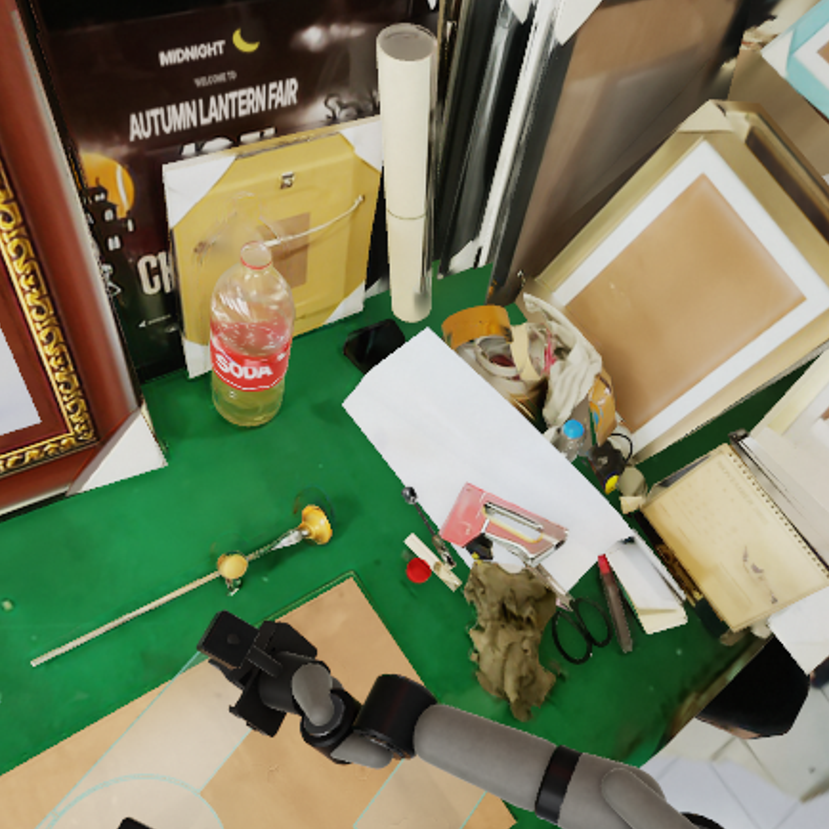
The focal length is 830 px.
Q1. width of the beige calendar seen at [742, 531]?
(A) 21.4 cm
(B) 14.8 cm
A1. A

Q2. distance the brown rag seen at [505, 595] and the beige calendar seen at [742, 531]
(A) 12.3 cm
(B) 30.5 cm
(C) 48.0 cm
(D) 19.4 cm
A2. B

